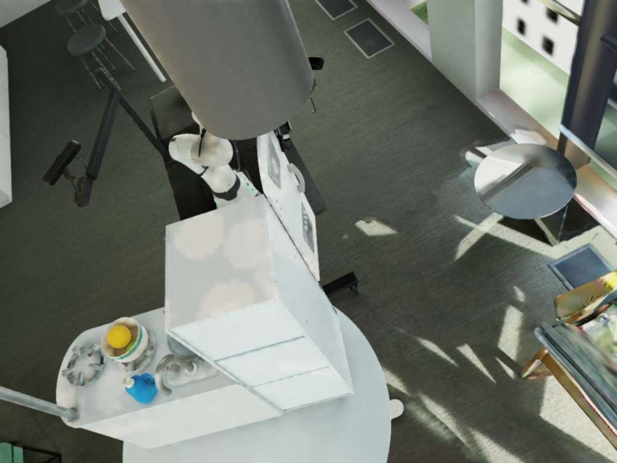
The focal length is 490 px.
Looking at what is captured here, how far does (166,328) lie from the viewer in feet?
3.382

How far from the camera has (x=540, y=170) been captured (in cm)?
233.3

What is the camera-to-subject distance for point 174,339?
1.477 meters

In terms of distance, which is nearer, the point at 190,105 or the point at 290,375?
the point at 190,105

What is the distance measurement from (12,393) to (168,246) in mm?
556

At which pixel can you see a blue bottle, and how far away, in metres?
(142, 389), 1.317 metres

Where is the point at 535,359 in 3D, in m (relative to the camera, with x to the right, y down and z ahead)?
(0.985, 0.555, 2.115)

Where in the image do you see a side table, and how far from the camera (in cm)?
(537,172), 233.2 cm

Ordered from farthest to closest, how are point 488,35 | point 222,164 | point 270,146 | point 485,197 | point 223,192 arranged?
point 488,35 > point 485,197 > point 223,192 > point 222,164 > point 270,146

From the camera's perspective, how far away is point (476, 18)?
8.582ft

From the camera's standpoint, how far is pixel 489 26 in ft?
8.842

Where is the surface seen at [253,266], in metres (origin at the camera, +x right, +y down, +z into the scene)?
(-0.119, 0.076, 1.052)

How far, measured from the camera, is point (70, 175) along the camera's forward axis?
1.674 meters

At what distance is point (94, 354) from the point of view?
4.958 feet

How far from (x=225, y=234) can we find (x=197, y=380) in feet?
1.613

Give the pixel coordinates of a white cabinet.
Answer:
(232, 311)

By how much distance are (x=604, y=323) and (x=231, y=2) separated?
1954 mm

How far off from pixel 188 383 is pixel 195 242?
47.0 centimetres

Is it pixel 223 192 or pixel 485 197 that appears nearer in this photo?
pixel 223 192

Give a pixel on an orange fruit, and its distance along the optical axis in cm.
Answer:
(114, 339), 141.4 cm

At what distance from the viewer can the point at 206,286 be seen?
106.1cm
